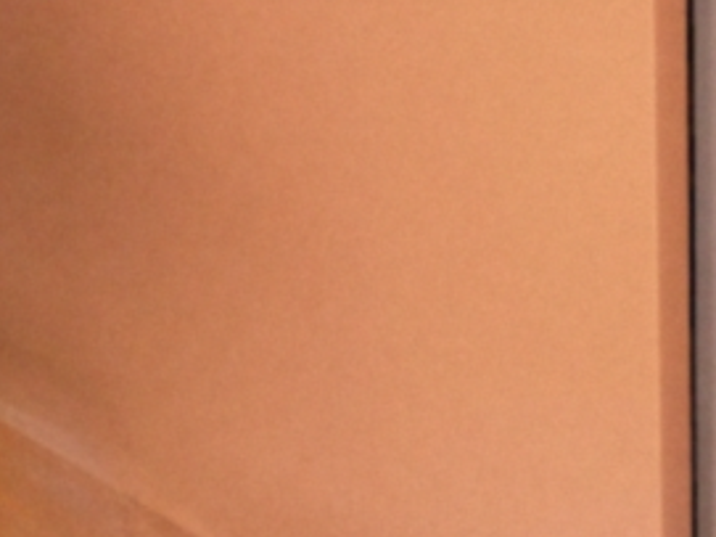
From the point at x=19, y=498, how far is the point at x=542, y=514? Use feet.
~1.5 ft

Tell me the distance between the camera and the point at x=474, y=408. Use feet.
~8.7 ft

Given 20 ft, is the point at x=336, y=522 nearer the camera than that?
yes

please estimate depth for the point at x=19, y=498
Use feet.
~9.8 ft

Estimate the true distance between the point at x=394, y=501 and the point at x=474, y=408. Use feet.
~0.4 ft

